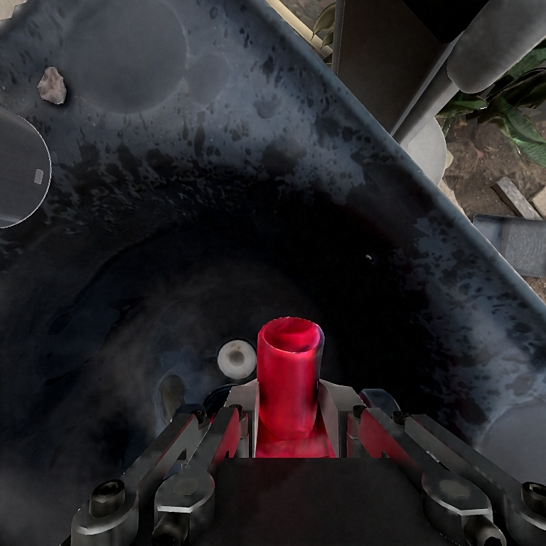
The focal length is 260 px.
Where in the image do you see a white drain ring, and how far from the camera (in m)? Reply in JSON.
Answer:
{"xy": [230, 362], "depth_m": 0.406}

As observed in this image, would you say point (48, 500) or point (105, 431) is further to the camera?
point (105, 431)

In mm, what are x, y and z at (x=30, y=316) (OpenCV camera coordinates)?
(-236, 43, 257)

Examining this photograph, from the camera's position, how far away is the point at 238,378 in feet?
1.313

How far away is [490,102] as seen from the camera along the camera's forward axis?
3.774 feet

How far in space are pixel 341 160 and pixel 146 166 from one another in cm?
16.1

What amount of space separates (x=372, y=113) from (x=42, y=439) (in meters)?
0.676

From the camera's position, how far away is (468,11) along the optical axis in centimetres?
26.6

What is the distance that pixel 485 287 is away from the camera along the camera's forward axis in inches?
8.07

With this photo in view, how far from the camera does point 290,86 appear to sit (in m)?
0.209

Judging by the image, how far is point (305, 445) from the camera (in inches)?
5.48

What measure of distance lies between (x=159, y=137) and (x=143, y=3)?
108mm

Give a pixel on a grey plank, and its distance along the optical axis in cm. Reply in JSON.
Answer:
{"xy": [517, 205], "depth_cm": 125.7}

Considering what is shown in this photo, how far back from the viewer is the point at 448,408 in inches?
9.10

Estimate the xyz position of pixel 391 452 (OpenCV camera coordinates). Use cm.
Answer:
(3.1, 4.7, 6.9)

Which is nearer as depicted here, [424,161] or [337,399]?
[337,399]

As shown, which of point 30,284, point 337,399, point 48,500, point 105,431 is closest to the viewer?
point 337,399

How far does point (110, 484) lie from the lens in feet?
0.159

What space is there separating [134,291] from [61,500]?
8.94 inches
